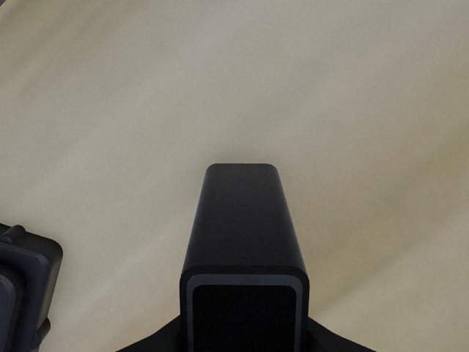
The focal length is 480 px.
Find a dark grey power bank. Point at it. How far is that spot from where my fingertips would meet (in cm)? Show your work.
Where the fingertips would meet: pixel (242, 328), depth ≈ 16.5 cm
Dark grey power bank: pixel (226, 288), depth ≈ 12.4 cm
Ahead = object depth - fingertip depth = 12.4 - 16.5 = -4.1 cm
Right of the fingertips ≈ -0.5 cm
Down from the fingertips ≈ -2.3 cm
Distance = √(ahead² + right² + down²) = √((-4.1)² + (-0.5)² + (-2.3)²) = 4.7 cm
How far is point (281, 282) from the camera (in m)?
0.123
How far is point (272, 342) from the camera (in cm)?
12.8
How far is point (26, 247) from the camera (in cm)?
23.2
